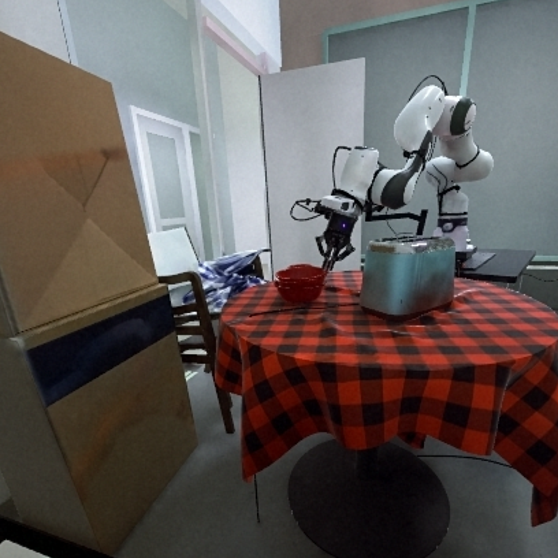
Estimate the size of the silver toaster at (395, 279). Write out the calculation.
Actual span ≈ 23.4 cm
Edge pixels: (362, 279), (453, 279)
Span in the image = 453 - 362 = 91 px
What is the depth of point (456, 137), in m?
1.178
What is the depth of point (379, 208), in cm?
173.3
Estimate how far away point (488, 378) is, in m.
0.580
